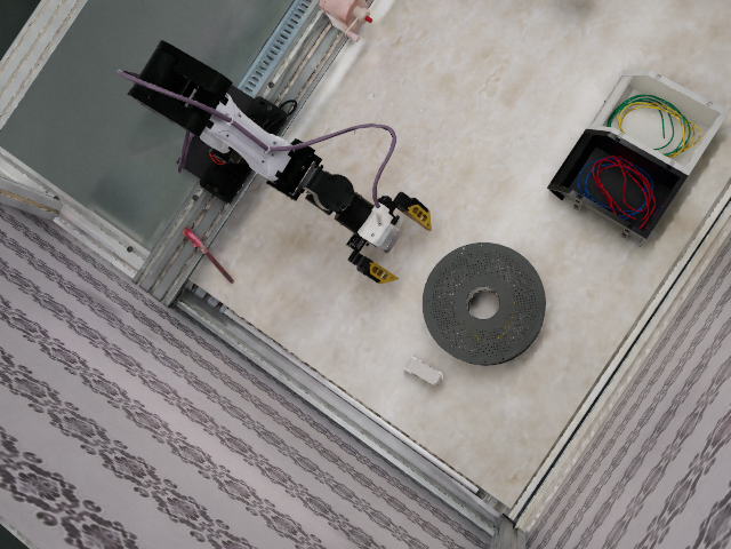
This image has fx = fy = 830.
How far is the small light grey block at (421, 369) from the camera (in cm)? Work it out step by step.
Physical size ≈ 6.4 cm
Endpoints: (408, 362), (442, 381)
Apparent size = sqrt((442 - 408)^2 + (381 - 362)^2) = 39 px
Depth = focal length * physical size / apparent size = 830 * 6.4 / 39 = 136.2 cm
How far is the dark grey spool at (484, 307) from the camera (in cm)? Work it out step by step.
Physical size ≈ 21.0 cm
Endpoints: (484, 242), (484, 365)
Apparent size = 365 - 242 = 123 px
Depth = focal length * physical size / apparent size = 830 * 21.0 / 123 = 141.7 cm
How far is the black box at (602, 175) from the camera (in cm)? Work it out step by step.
Physical size ≈ 18.5 cm
Endpoints: (568, 155), (664, 212)
Apparent size = sqrt((664 - 568)^2 + (212 - 155)^2) = 112 px
Depth = focal length * physical size / apparent size = 830 * 18.5 / 112 = 137.1 cm
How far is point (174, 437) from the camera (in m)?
0.86
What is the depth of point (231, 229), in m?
1.52
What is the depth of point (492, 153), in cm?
144.3
